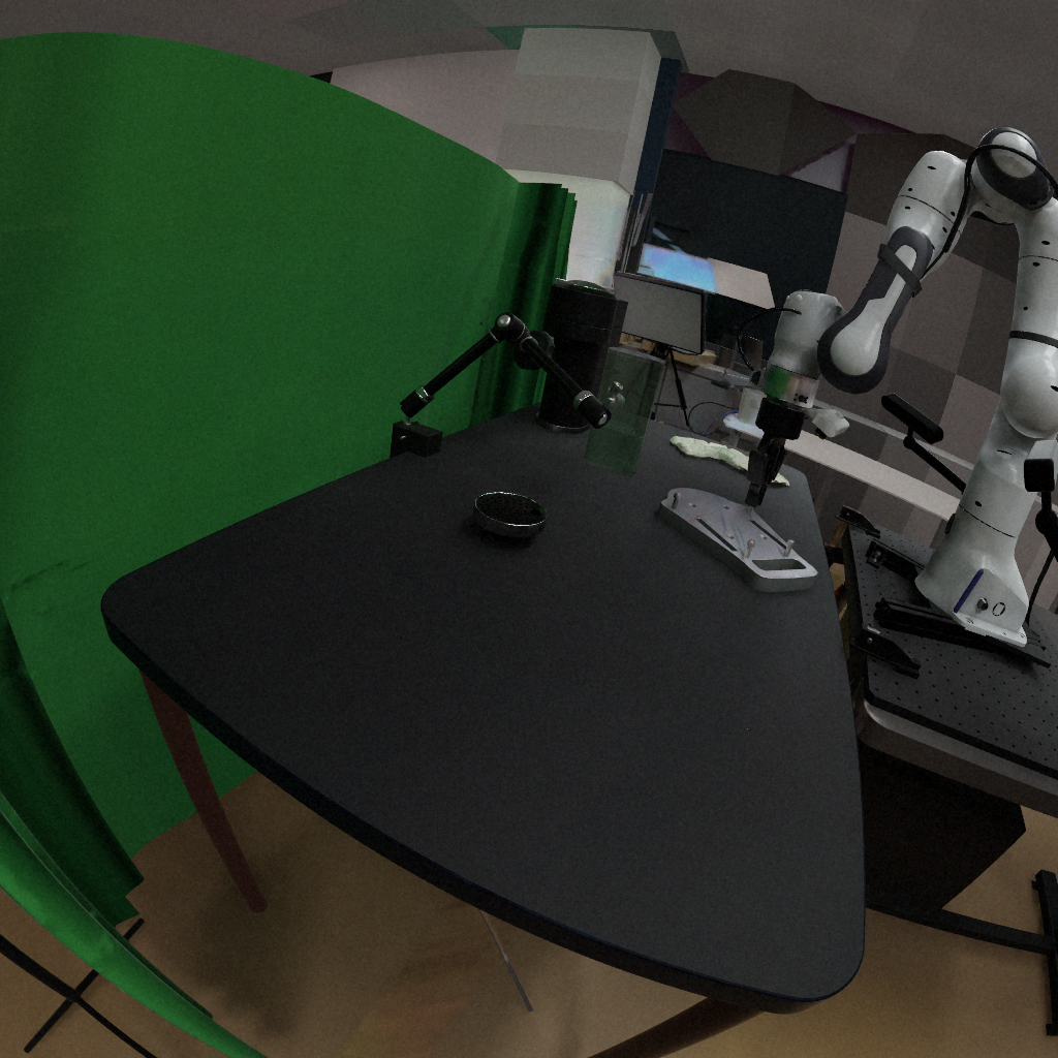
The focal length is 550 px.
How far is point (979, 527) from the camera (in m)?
0.586
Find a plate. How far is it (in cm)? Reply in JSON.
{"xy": [756, 560], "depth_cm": 69.4}
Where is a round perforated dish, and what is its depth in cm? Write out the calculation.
Position in the image: (520, 533)
Edge pixels: (473, 511), (544, 525)
Apparent size = √((544 − 473)² + (525 − 511)²) = 72 px
Real size ≈ 8.4 cm
Distance from the camera = focal length × real size ÷ apparent size = 550 × 8.4 ÷ 72 = 64.2 cm
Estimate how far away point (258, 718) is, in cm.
34.4
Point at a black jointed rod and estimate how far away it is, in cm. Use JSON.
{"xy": [534, 351], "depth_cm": 79.5}
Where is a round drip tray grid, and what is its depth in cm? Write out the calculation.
Position in the image: (500, 503)
Edge pixels: (476, 503), (545, 516)
Apparent size = √((545 − 476)² + (516 − 503)²) = 70 px
Real size ≈ 8.4 cm
Distance from the camera = focal length × real size ÷ apparent size = 550 × 8.4 ÷ 70 = 66.0 cm
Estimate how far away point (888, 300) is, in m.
0.559
